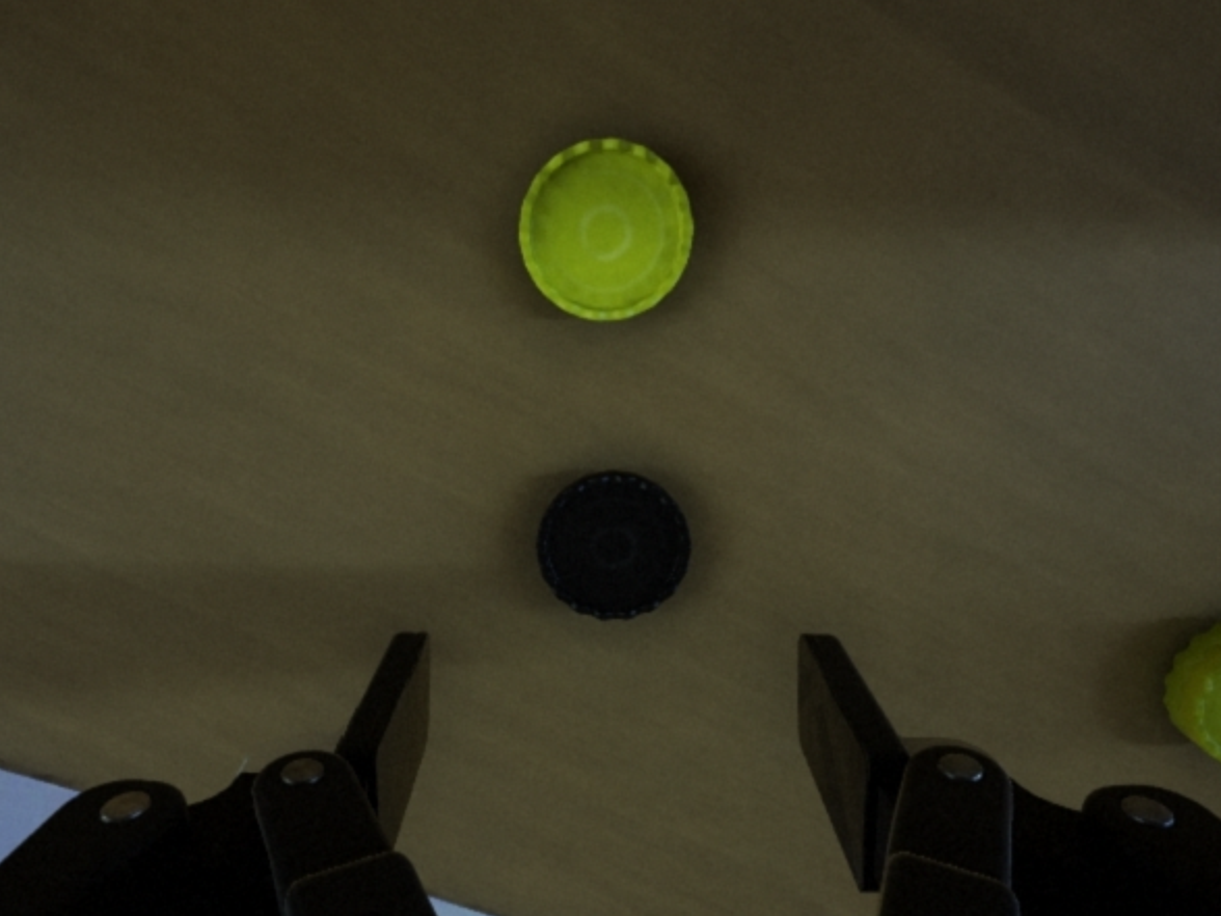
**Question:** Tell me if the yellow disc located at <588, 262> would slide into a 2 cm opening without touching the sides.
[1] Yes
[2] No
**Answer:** 2

